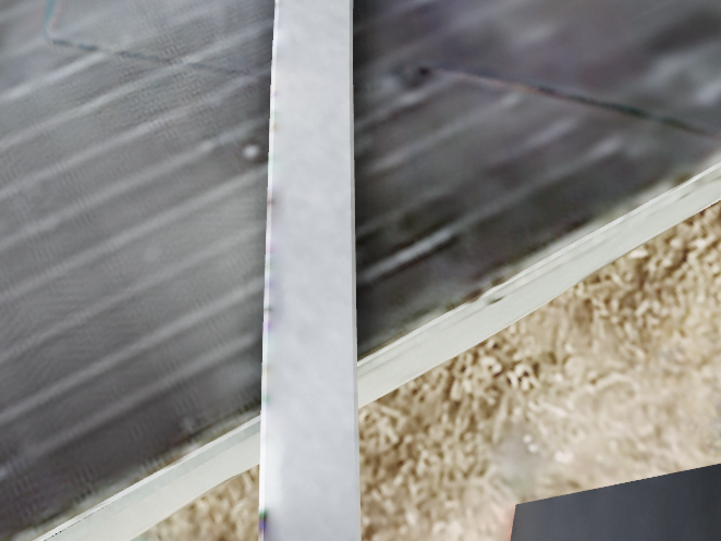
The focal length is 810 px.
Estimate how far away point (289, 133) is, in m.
0.196
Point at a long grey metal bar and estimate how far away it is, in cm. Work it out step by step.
Pixel: (304, 182)
Opposite edges: (266, 212), (355, 212)
Apparent span = 355 − 266 = 89 px
Real span ≈ 2.1 cm
Distance = focal length × real span ÷ apparent span = 810 × 2.1 ÷ 89 = 19.1 cm
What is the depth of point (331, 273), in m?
0.181
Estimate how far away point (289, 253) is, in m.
0.184
